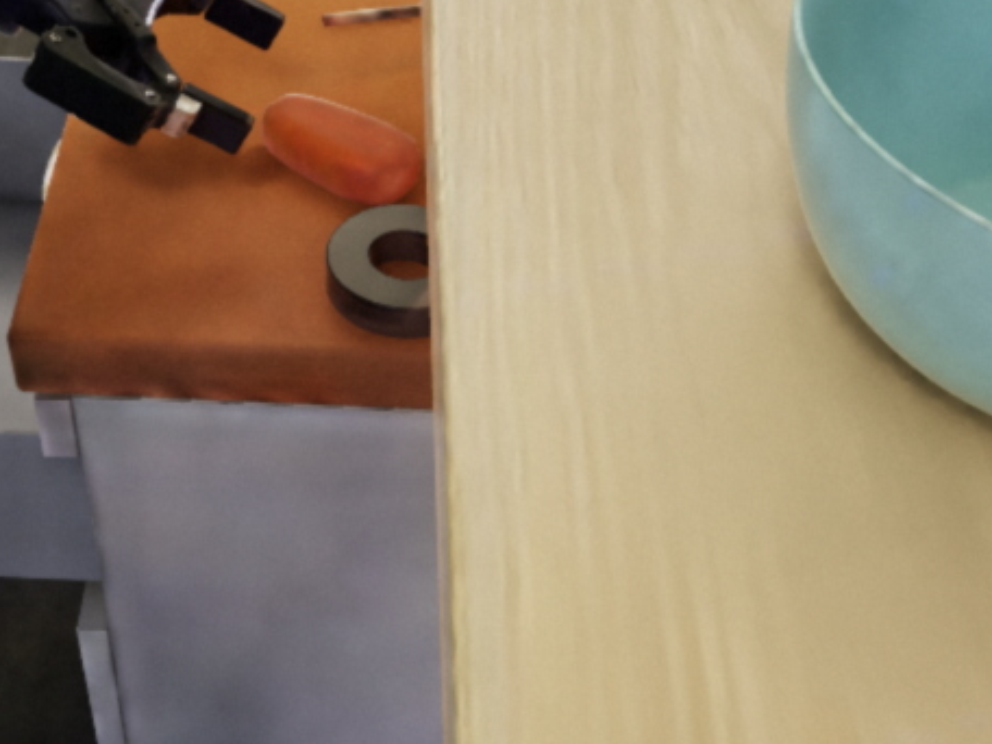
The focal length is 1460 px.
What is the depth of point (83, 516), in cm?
79.9
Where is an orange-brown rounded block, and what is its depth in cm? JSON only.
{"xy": [344, 164], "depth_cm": 72.4}
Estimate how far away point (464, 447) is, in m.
0.327
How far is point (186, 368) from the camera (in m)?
0.674
